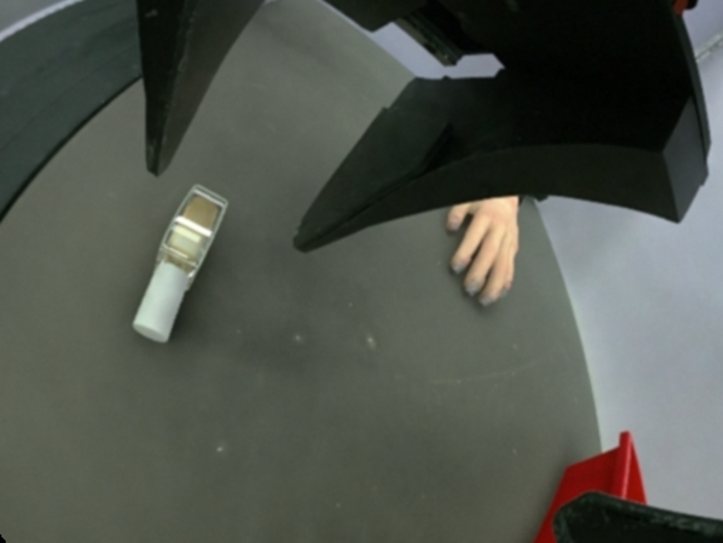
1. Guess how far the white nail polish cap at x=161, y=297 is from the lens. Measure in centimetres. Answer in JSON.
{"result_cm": 10.8}
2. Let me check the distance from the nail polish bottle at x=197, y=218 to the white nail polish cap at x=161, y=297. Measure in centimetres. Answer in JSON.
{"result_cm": 3.6}
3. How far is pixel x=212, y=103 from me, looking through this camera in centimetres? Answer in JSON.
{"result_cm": 19.2}
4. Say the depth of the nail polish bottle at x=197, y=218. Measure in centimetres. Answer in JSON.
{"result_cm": 12.3}
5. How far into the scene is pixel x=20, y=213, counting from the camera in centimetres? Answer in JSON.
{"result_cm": 8.8}
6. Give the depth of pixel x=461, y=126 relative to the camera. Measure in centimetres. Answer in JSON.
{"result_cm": 6.7}
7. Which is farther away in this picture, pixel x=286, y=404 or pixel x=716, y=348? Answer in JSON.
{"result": "pixel x=716, y=348"}
